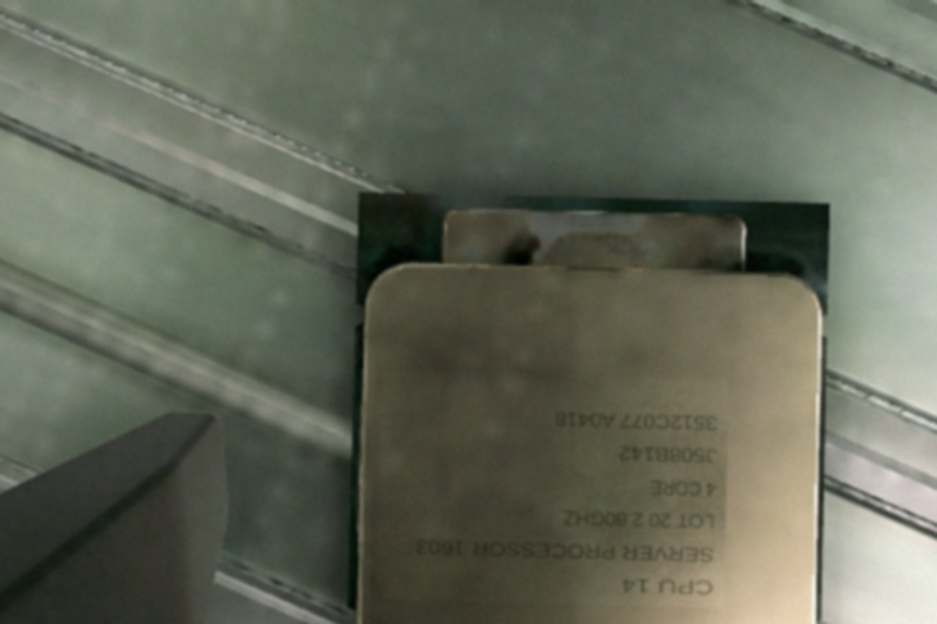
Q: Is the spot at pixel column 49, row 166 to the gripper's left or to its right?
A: left
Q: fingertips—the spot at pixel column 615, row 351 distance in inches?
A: approx. 0.7 inches
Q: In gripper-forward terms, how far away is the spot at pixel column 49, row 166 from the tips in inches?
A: approx. 1.1 inches
